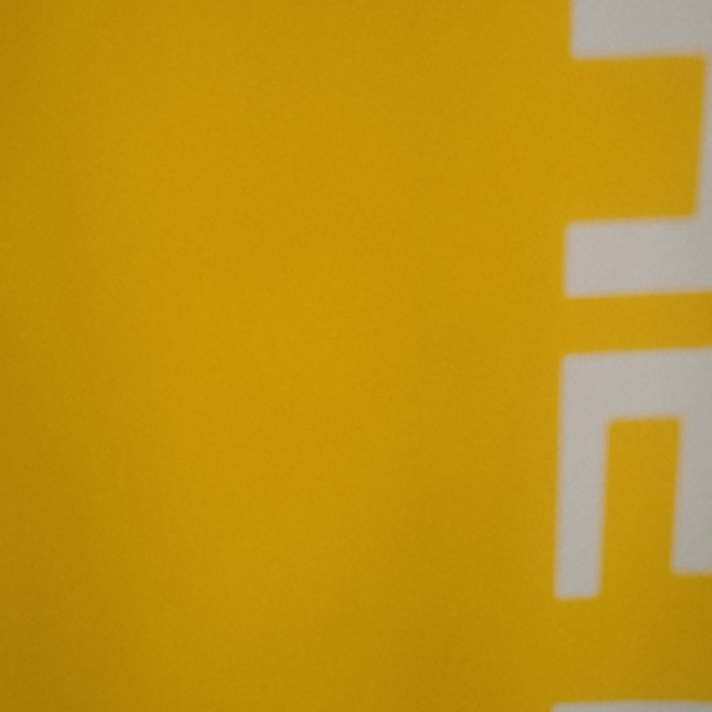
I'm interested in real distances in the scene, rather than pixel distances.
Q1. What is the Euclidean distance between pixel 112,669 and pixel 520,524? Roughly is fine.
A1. ~2 cm.

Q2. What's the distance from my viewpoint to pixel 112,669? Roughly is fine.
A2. ~7 cm.

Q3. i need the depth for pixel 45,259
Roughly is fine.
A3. ~6 cm.

